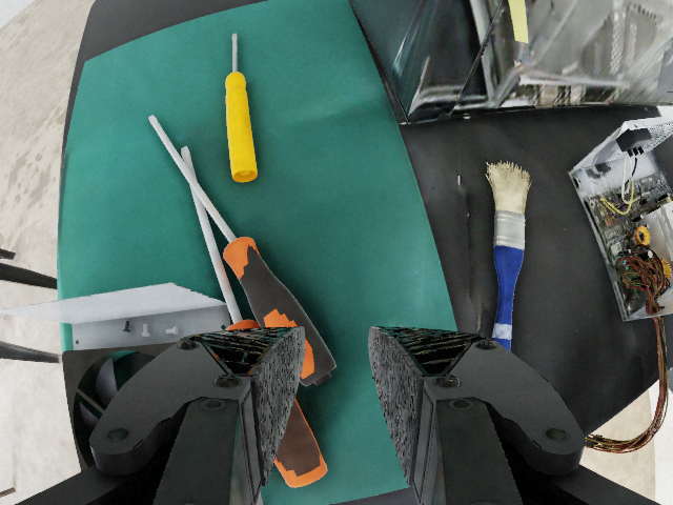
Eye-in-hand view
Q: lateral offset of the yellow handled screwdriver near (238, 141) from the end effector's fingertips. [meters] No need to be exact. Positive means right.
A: -0.07
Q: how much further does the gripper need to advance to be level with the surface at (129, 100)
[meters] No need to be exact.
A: 0.15
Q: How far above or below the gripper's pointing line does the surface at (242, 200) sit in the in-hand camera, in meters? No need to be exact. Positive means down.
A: -0.07
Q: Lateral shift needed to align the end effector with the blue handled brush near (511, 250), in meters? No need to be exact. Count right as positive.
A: 0.12
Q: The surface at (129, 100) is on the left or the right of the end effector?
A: left
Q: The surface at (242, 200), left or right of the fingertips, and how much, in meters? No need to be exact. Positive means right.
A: -0.07
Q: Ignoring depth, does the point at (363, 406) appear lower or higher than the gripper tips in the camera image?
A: lower
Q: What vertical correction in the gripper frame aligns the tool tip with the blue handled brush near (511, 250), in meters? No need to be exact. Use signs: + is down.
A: -0.03
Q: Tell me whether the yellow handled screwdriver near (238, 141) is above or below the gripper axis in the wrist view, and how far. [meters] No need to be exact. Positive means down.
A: -0.11
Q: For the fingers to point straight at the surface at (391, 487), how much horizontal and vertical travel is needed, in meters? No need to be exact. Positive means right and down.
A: (0.04, 0.13)
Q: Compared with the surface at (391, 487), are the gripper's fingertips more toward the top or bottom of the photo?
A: top
